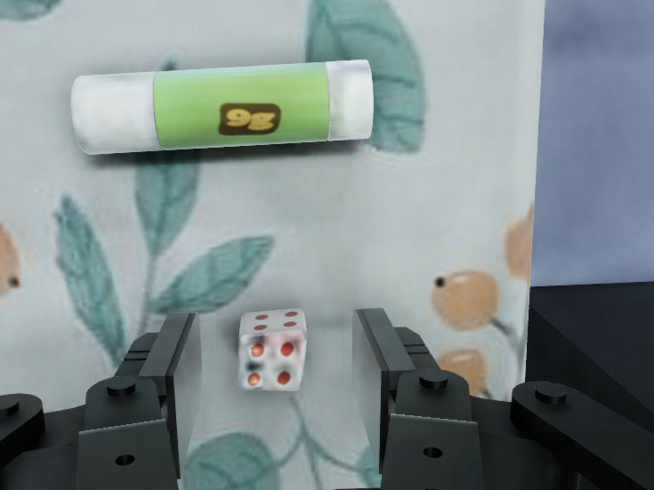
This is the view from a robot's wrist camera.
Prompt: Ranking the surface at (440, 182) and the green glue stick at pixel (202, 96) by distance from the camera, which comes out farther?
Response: surface at (440, 182)

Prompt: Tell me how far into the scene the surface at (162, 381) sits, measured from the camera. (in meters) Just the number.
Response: 0.118

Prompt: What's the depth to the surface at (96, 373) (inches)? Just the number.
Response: 6.7

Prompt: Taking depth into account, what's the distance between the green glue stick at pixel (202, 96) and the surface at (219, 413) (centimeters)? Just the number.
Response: 8.8

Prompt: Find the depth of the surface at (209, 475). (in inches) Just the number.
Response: 7.2

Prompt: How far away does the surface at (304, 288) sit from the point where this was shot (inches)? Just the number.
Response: 6.7

